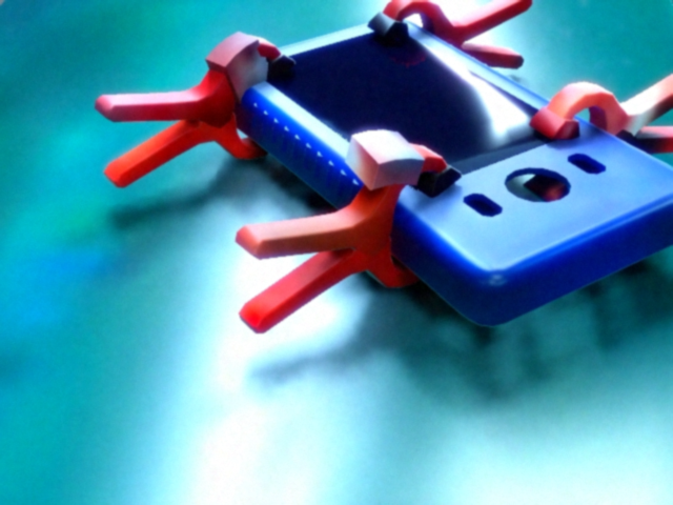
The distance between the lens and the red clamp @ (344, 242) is 37 cm.
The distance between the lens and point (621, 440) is 34 cm.
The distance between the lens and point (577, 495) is 32 cm.
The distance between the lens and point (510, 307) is 35 cm.
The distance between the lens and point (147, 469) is 33 cm.
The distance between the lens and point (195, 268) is 42 cm.
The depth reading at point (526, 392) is 36 cm.
